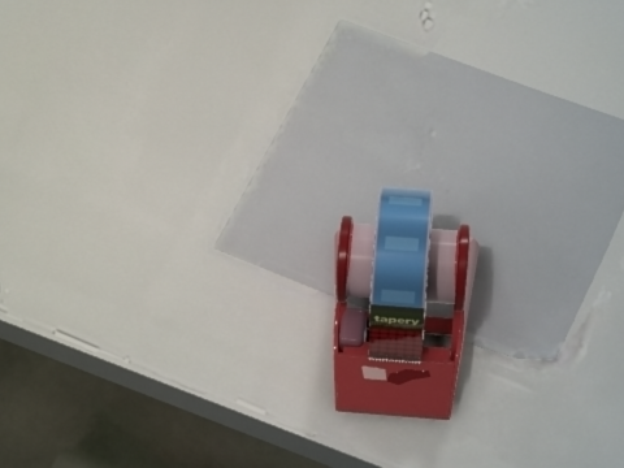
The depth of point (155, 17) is one hundred six centimetres.
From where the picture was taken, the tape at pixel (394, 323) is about ninety-one centimetres away.
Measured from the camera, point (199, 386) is ninety-six centimetres away.
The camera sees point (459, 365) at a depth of ninety-six centimetres.
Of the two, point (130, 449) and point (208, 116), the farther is point (130, 449).
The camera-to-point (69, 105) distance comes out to one hundred three centimetres.
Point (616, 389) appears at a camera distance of ninety-five centimetres.
